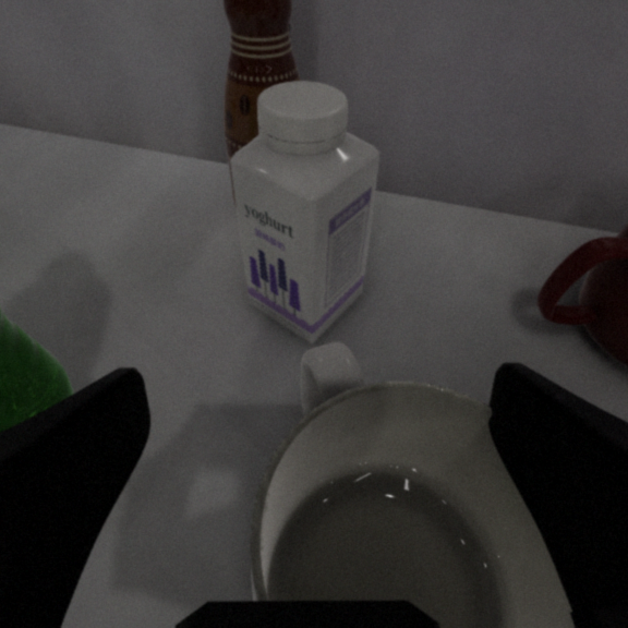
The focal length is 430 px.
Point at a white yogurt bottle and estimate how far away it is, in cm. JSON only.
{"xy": [306, 148], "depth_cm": 17.9}
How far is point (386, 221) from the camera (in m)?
0.330
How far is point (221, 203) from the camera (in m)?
0.340
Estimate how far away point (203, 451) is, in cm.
20.5
